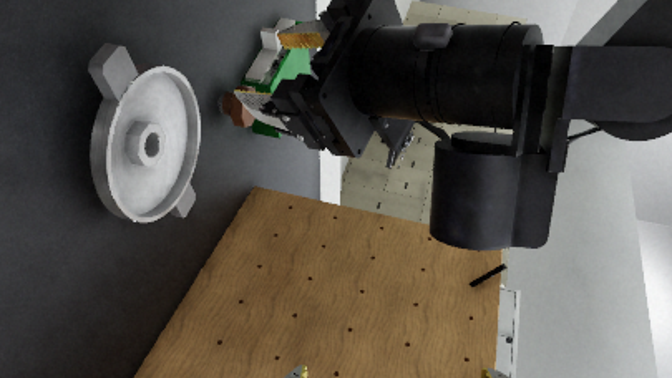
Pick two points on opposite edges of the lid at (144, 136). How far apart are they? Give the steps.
Real span ≈ 11.6 cm
Edge pixels: (143, 63), (146, 221)
Span in pixels = √((146 - 143)² + (221 - 63)²) = 158 px
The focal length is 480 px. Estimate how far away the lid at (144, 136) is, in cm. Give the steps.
Distance from the camera = focal length · real span / span in pixels = 480 · 11.6 / 158 = 35.2 cm
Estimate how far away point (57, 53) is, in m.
0.28
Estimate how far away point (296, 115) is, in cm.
30.7
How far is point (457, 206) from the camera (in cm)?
28.1
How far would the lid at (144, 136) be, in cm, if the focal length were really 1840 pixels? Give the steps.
Distance from the camera = focal length · real span / span in pixels = 1840 · 11.6 / 158 = 135.1 cm
